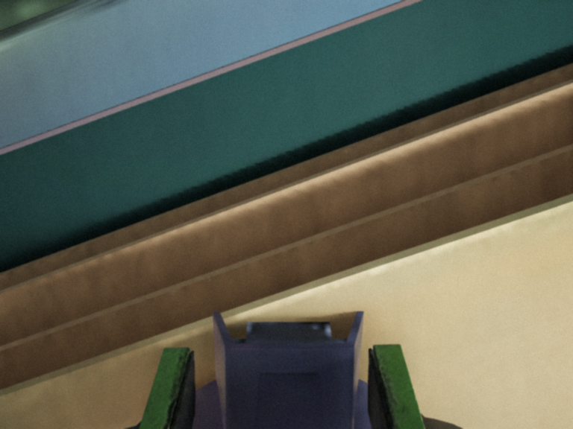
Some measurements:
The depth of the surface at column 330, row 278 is 159 millimeters.
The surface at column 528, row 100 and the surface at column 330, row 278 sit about 103 millimeters from each other.
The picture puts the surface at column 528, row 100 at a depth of 199 millimeters.
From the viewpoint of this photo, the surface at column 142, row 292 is 227 millimeters away.
